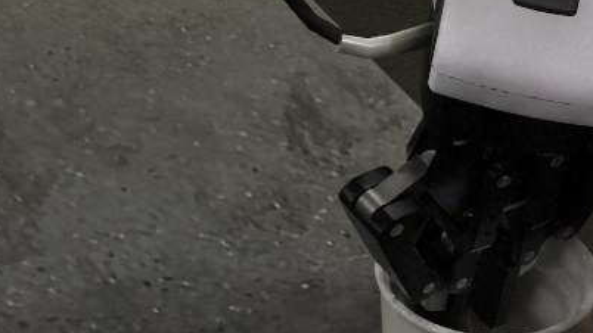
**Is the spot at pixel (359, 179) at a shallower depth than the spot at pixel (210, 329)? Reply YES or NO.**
YES

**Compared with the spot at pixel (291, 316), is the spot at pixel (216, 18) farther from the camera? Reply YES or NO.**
YES

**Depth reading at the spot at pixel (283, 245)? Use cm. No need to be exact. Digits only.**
105

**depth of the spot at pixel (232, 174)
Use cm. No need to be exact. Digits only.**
110

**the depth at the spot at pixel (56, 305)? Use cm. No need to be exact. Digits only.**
100

